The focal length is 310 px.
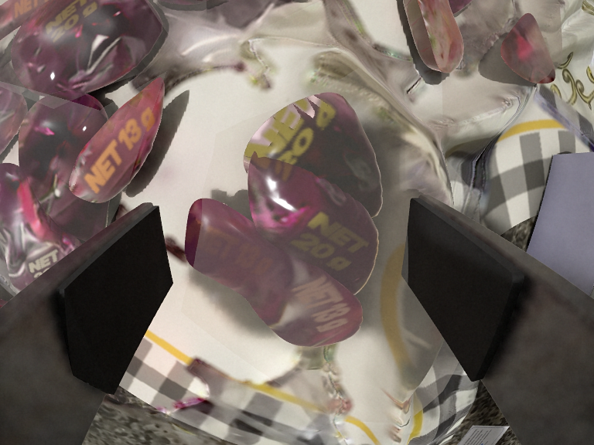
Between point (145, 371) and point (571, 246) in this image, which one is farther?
point (145, 371)

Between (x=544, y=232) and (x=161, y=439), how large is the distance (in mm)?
298

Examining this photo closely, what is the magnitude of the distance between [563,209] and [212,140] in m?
0.200

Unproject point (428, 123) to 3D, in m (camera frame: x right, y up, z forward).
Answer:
(0.055, 0.041, 0.115)

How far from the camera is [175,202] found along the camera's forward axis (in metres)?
0.144

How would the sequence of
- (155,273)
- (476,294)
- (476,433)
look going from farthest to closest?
(476,433), (155,273), (476,294)

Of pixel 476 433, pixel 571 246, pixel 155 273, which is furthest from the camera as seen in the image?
pixel 476 433

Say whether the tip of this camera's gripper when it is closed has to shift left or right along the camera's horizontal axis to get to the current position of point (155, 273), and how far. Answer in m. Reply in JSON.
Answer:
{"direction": "left", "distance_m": 0.039}

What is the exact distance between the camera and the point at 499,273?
4.9cm

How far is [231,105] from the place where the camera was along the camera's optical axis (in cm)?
13.7

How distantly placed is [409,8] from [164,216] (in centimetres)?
15.6

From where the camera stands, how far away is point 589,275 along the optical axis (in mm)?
102

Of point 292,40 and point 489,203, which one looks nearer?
point 292,40

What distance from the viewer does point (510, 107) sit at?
11.2cm

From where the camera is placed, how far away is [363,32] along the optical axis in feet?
0.434

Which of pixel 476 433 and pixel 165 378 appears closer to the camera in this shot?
pixel 165 378

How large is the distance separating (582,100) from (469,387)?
0.749ft

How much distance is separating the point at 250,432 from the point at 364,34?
24.8cm

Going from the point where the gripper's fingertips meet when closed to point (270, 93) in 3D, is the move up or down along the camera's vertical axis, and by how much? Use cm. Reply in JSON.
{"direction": "up", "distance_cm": 6.7}

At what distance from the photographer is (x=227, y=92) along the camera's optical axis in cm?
13.5

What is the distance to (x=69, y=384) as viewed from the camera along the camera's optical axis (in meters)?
0.040

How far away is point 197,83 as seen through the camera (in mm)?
134

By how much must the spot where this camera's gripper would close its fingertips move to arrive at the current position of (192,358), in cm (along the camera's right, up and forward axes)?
(-5.8, -7.2, 6.2)

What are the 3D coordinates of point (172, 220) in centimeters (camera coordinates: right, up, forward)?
(-6.3, 0.1, 14.5)

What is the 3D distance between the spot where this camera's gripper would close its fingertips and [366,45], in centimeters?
10.9

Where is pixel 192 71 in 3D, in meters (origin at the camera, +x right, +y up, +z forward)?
(-0.052, 0.075, 0.133)
